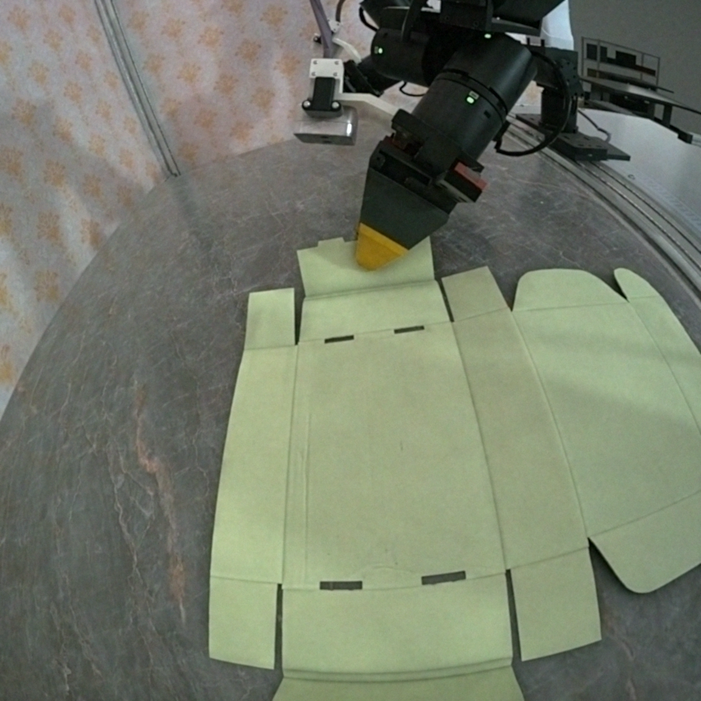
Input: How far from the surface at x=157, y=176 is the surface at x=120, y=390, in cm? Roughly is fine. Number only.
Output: 67
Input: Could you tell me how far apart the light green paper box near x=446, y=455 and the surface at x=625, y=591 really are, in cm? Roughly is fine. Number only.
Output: 12
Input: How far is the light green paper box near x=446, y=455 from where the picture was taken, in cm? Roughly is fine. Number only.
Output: 16
